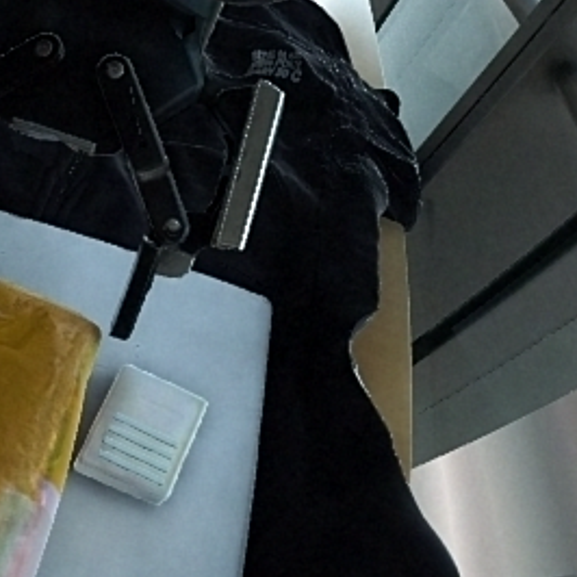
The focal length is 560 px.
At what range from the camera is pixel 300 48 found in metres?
0.449

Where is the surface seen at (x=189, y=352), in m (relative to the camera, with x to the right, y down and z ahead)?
(-0.049, 0.032, 0.272)

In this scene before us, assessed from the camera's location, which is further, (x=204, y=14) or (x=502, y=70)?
(x=502, y=70)

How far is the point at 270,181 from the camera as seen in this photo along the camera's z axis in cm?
36.1

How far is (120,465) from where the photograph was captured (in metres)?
0.207

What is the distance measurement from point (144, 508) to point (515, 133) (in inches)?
17.87

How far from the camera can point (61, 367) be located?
17.6 cm

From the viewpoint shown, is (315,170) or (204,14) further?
(315,170)

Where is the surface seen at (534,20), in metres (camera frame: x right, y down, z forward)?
(0.232, -0.245, 0.440)

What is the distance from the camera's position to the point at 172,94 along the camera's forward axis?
0.591 ft

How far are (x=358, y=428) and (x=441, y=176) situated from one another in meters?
0.344

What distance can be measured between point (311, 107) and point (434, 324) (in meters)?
0.389

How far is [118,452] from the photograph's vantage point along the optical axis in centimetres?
21.0

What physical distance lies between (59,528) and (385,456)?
154 millimetres

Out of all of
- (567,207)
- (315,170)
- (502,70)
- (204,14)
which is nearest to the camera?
(204,14)

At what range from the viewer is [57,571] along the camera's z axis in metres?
0.187

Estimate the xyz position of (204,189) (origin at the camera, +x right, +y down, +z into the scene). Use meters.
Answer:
(-0.051, -0.062, 0.344)

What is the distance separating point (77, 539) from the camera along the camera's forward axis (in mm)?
198

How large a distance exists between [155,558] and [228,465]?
58mm

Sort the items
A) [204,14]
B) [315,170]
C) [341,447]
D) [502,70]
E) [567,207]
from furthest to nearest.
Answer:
[567,207]
[502,70]
[315,170]
[341,447]
[204,14]

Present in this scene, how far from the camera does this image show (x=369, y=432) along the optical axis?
0.875ft

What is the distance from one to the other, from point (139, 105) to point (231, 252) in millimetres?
165
